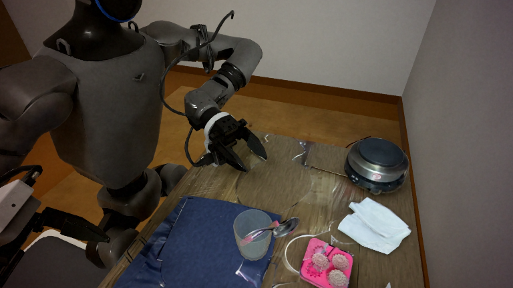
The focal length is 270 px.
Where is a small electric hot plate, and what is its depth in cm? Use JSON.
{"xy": [366, 165], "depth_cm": 63.9}
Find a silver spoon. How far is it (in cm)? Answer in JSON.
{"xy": [286, 226], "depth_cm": 45.2}
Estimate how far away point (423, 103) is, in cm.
171.9
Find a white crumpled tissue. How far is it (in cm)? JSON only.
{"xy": [384, 231], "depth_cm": 56.1}
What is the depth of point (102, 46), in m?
0.421
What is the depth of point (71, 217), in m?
0.311
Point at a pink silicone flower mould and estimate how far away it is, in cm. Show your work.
Pixel: (310, 269)
Edges: (303, 258), (350, 274)
Size in the image = √((350 - 303)² + (274 - 258)²) = 50 px
Real size ≈ 8.7 cm
Depth = focal length × real size / size in the image = 270 × 8.7 / 50 = 47.0 cm
